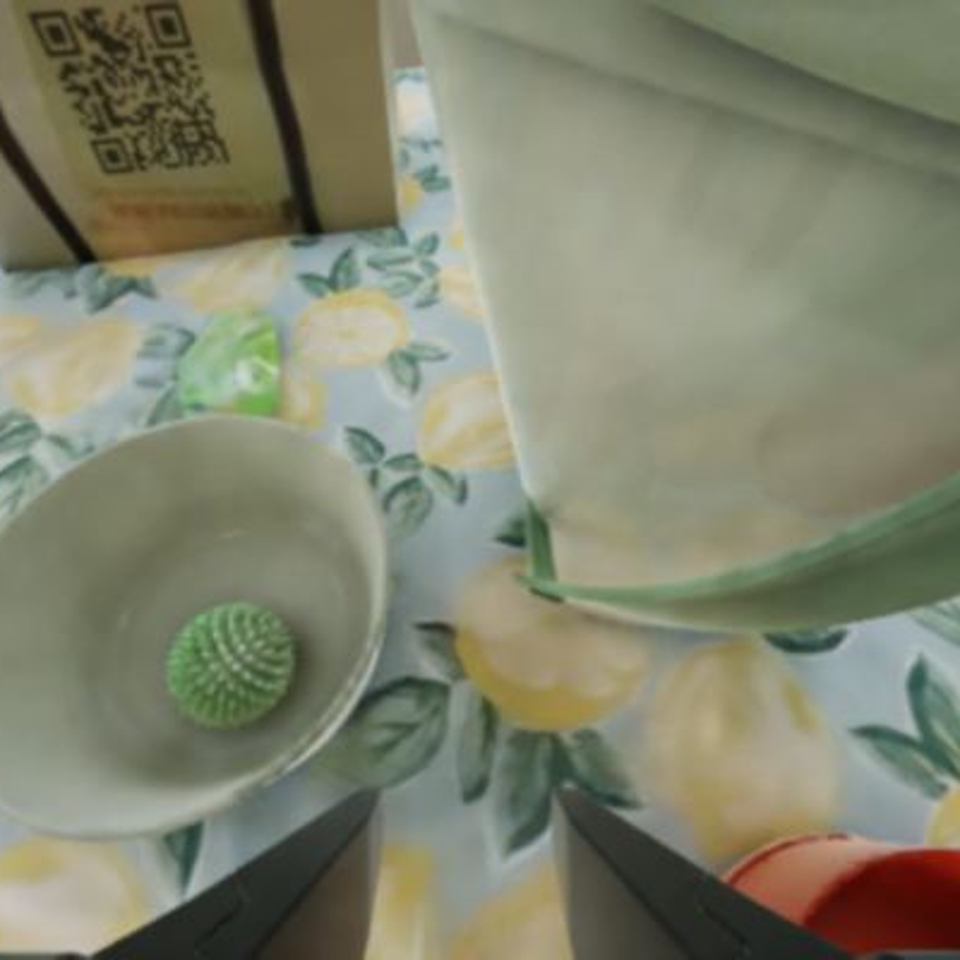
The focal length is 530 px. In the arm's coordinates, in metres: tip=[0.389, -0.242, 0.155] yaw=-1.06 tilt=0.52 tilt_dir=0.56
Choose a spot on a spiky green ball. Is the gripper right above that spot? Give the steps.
Spiky green ball: at (248, 644)
Spot straight below the gripper: (475, 825)
Error right in the image ≈ -0.081 m
Error up in the image ≈ 0.056 m
Image right, in the arm's axes = (cos(yaw), sin(yaw)) = (cos(-1.06), sin(-1.06)) = (0.489, -0.872)
Image up, in the arm's axes = (-sin(yaw), cos(yaw)) = (0.872, 0.489)
Move = error right * image right + error up * image up = -0.081 * (0.489, -0.872) + 0.056 * (0.872, 0.489) = (0.009, 0.098) m
Goal = tip + move = (0.389, -0.242) + (0.009, 0.098) = (0.398, -0.144) m
Length of the move = sqrt(0.009^2 + 0.098^2) = 0.098 m
Lined up (within 0.02 m)? 0.098 >= 0.02, so no
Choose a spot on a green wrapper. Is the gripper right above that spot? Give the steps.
Green wrapper: at (238, 339)
Spot straight below the gripper: (475, 825)
Error right in the image ≈ -0.141 m
Error up in the image ≈ 0.251 m
Image right, in the arm's axes = (cos(yaw), sin(yaw)) = (cos(-1.06), sin(-1.06)) = (0.489, -0.872)
Image up, in the arm's axes = (-sin(yaw), cos(yaw)) = (0.872, 0.489)
Move = error right * image right + error up * image up = -0.141 * (0.489, -0.872) + 0.251 * (0.872, 0.489) = (0.150, 0.246) m
Goal = tip + move = (0.389, -0.242) + (0.150, 0.246) = (0.539, 0.004) m
Length of the move = sqrt(0.150^2 + 0.246^2) = 0.288 m
Lined up (within 0.02 m)? 0.288 >= 0.02, so no
